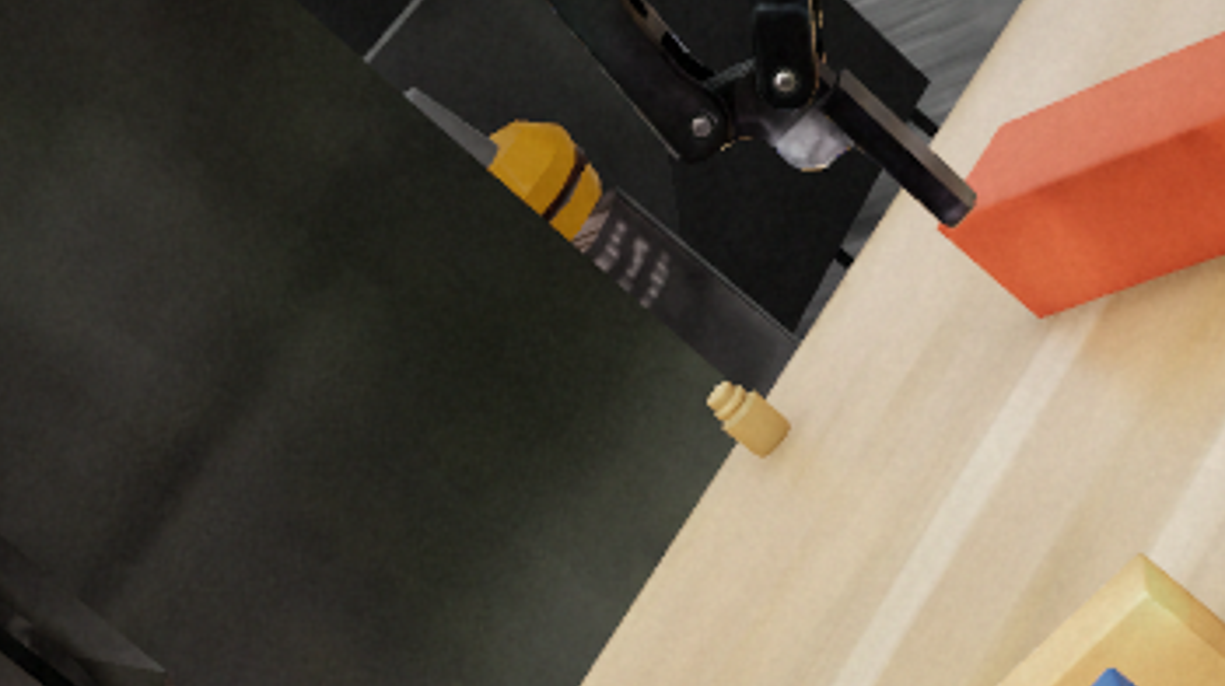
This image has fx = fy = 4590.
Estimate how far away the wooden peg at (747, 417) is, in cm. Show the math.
Physical size ~ 2.4 cm
Endpoints: (714, 389), (779, 444)
Size in pixels = sqrt((779 - 714)**2 + (444 - 389)**2) = 85 px
Distance from the camera = focal length * physical size / size in pixels = 4590 * 2.4 / 85 = 129.6 cm
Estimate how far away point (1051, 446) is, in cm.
113.6
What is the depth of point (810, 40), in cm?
90.7
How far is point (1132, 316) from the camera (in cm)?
115.3
